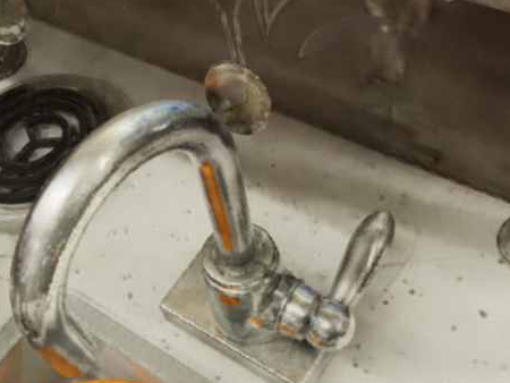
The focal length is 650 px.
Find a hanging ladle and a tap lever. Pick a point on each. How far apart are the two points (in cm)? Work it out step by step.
Hanging ladle: at (235, 83), depth ≈ 33.2 cm
Tap lever: at (365, 258), depth ≈ 30.6 cm
Gap across the image ≈ 10.7 cm
Depth gap = 33.2 - 30.6 = 2.6 cm
Total distance = sqrt(gap across the image^2 + depth gap^2) = sqrt(10.7^2 + 2.6^2) = 11.0 cm
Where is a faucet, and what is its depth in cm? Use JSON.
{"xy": [65, 343], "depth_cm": 20.8}
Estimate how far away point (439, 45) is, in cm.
31.4
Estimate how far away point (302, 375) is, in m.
0.319
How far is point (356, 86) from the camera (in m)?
0.371
